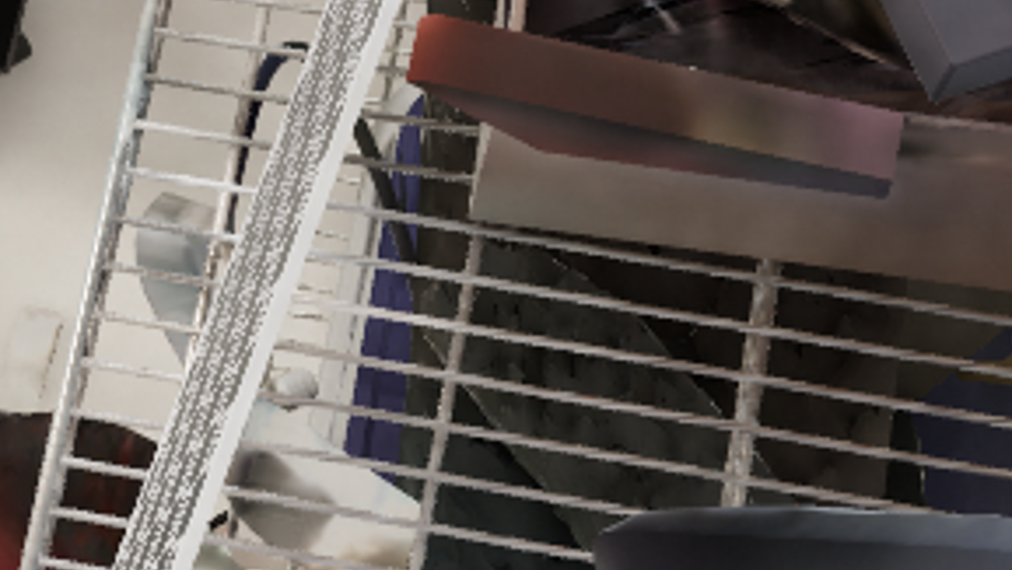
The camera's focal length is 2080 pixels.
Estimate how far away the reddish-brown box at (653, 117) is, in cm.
58.5
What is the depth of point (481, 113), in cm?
60.8
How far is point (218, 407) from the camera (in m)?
0.608
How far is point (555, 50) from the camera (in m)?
0.594
